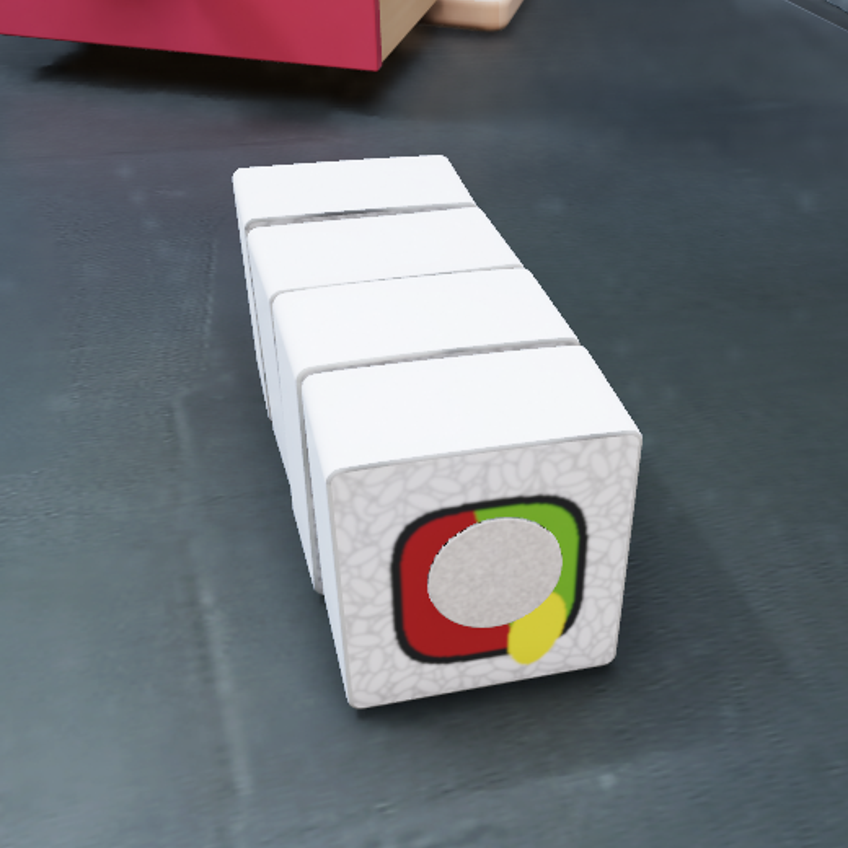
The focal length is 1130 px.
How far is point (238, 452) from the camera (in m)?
0.189
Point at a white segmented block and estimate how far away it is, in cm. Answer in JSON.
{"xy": [406, 475], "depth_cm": 12.5}
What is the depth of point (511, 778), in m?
0.139
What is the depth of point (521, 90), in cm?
34.6
